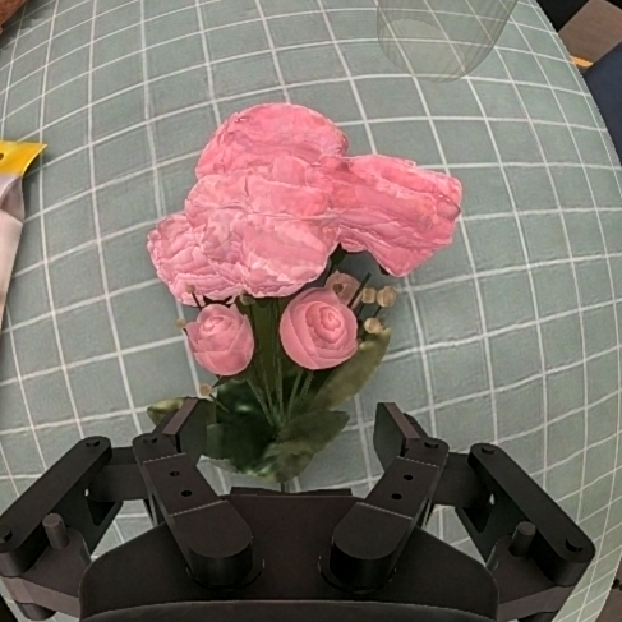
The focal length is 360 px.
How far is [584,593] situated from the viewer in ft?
0.755

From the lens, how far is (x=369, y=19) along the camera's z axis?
8.82 inches

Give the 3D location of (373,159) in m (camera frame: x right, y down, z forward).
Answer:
(0.021, -0.051, 0.113)

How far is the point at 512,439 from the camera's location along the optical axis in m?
0.224

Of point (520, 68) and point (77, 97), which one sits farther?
point (520, 68)

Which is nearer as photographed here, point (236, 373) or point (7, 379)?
point (236, 373)

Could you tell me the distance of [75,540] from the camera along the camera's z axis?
5.7cm

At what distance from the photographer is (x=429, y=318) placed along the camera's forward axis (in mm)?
221

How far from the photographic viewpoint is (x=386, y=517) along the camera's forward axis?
0.194 feet

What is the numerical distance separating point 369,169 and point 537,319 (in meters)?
0.191

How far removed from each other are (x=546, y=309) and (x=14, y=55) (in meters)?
0.533

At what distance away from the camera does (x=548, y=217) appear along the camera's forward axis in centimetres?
22.8

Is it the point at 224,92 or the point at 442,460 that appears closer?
the point at 442,460

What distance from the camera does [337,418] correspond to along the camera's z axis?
0.173m

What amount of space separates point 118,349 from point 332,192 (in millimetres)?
176

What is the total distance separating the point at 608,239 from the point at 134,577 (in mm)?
363

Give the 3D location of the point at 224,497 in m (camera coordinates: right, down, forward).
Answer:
(-0.021, 0.045, 0.076)
